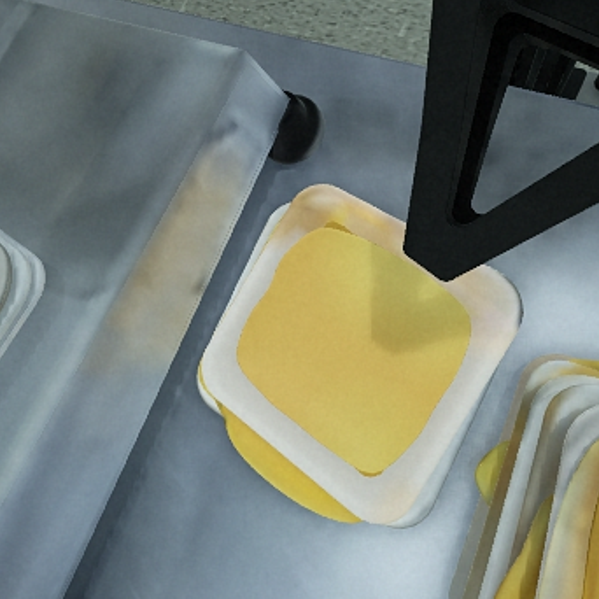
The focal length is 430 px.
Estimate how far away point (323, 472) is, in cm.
20.4
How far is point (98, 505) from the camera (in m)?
0.230
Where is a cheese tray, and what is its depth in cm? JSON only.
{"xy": [352, 342], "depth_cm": 21.5}
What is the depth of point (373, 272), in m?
0.215
